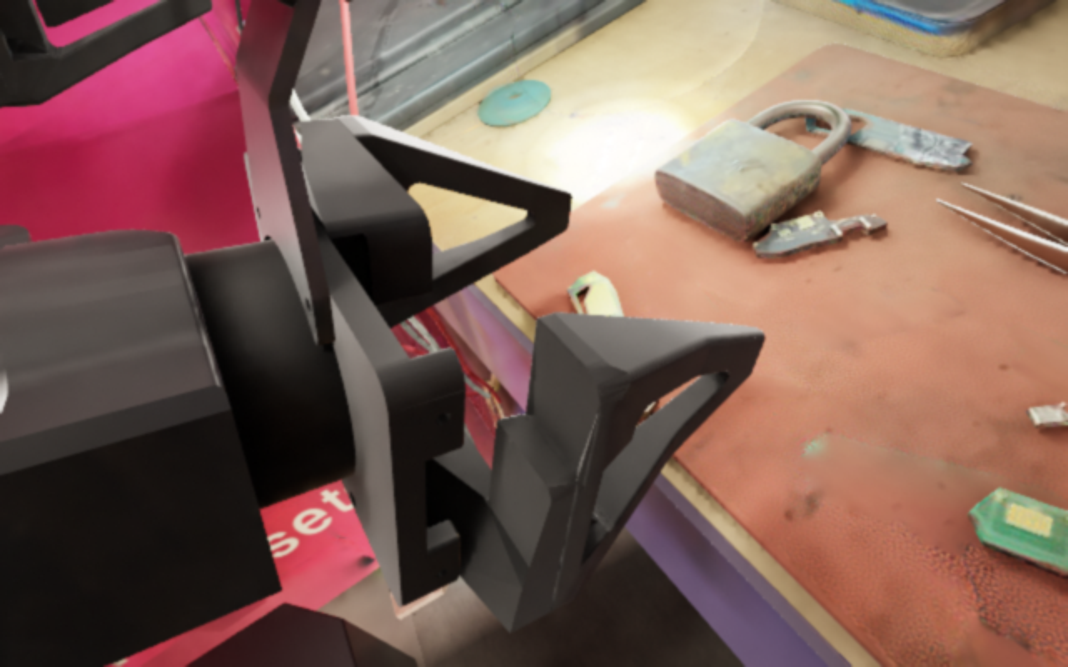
- Give the true size of the padlock along its longest axis.
A: 36 mm
B: 72 mm
C: 51 mm
D: 26 mm
- B
- Quick check: how far is the green circuit board at pixel column 1042, row 542 from the silver tweezers at pixel column 1035, row 249?
A: 92 mm
B: 52 mm
C: 16 mm
D: 29 mm
- A
- Which is nearest the camera out of the padlock and the teal round disc?
A: the teal round disc
B: the padlock
- B
- Of the two, the silver tweezers at pixel column 1035, row 249 and the green circuit board at pixel column 1042, row 542, which one is farther back?
A: the green circuit board
B: the silver tweezers
- B
